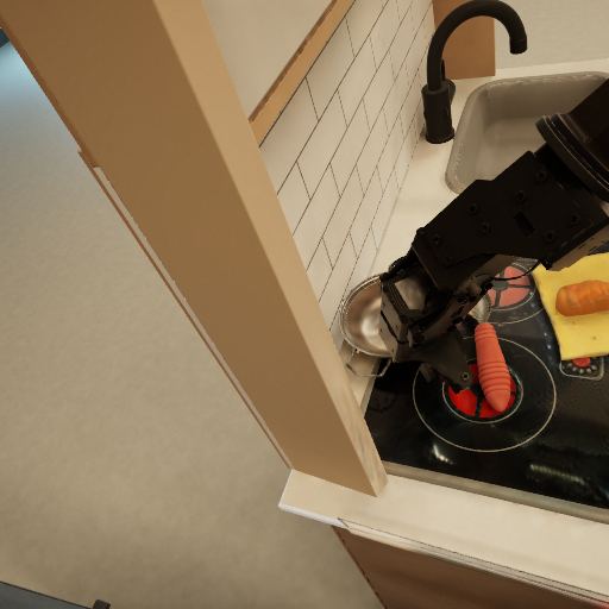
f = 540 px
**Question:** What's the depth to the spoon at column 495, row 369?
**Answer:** 41.9 cm

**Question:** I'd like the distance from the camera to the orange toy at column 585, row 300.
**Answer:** 43.4 cm

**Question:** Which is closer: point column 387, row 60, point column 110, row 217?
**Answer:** point column 387, row 60

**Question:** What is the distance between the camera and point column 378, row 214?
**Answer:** 57.2 cm

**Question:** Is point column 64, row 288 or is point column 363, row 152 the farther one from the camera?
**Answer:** point column 64, row 288

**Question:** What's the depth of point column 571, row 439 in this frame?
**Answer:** 38.5 cm

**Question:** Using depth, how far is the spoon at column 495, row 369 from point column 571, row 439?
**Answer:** 7.1 cm

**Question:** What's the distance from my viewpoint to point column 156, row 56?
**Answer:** 16.5 cm

